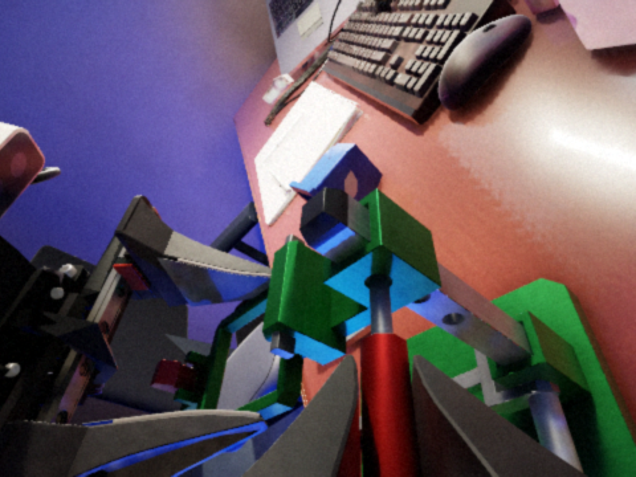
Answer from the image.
(1) Using depth, how far is the metal bar at <441, 306> from the black mouse at <480, 56>?
[a] 19.6 cm
[b] 30.8 cm
Solution: [b] 30.8 cm
(2) Identify the one closer to the camera: the surface at <318, 425> or the black mouse at <480, 56>.
[a] the black mouse at <480, 56>
[b] the surface at <318, 425>
Solution: [b] the surface at <318, 425>
(3) What's the camera's distance to the metal bar at <441, 306>?
[a] 32.4 cm
[b] 13.8 cm
[c] 21.1 cm
Solution: [b] 13.8 cm
(4) Of the two, the pin at <382, 429> and the surface at <509, 217>, which is closest to the camera?
[a] the pin at <382, 429>
[b] the surface at <509, 217>
Solution: [a] the pin at <382, 429>
(5) farther from camera: the surface at <121, 259> or the surface at <497, 219>?
[a] the surface at <497, 219>
[b] the surface at <121, 259>
Solution: [a] the surface at <497, 219>
(6) The surface at <469, 74> — depth?
[a] 35.9 cm
[b] 61.0 cm
[c] 103.7 cm
Solution: [a] 35.9 cm
(7) What's the distance to the surface at <486, 188> from the camera position?
[a] 18.5 cm
[b] 31.1 cm
Solution: [b] 31.1 cm
(8) From this vantage point, how far off is the surface at <49, 443>?
[a] 13.7 cm
[b] 20.4 cm
[c] 30.3 cm
Solution: [a] 13.7 cm
